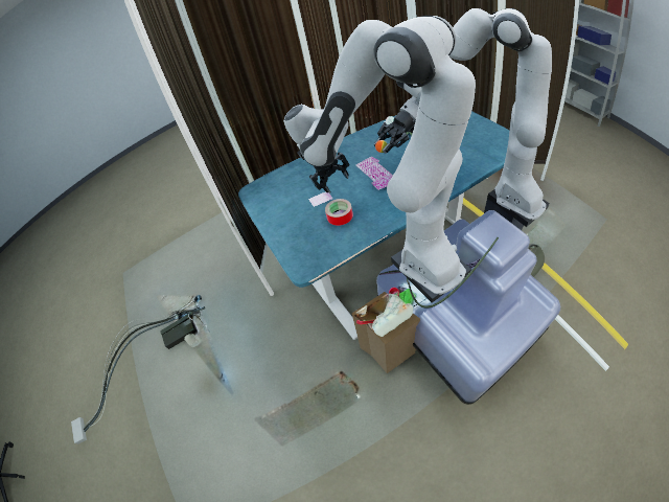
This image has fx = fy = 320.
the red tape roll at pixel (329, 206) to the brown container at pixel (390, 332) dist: 0.55 m
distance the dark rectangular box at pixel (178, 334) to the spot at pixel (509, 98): 2.66 m
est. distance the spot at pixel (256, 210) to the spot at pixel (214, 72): 0.77 m
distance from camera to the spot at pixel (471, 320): 1.18 m
